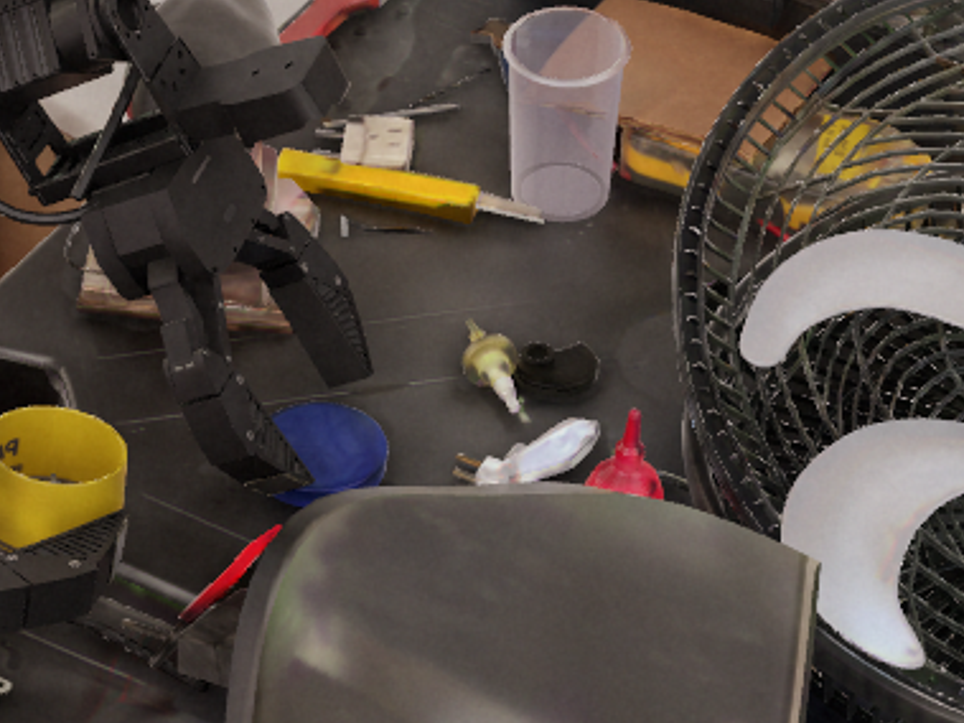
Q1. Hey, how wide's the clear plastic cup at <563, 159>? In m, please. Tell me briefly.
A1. It's about 0.06 meters across.

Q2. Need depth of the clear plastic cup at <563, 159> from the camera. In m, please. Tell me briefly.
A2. Its depth is about 2.34 meters.

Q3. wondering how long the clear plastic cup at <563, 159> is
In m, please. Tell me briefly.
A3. About 0.12 meters.

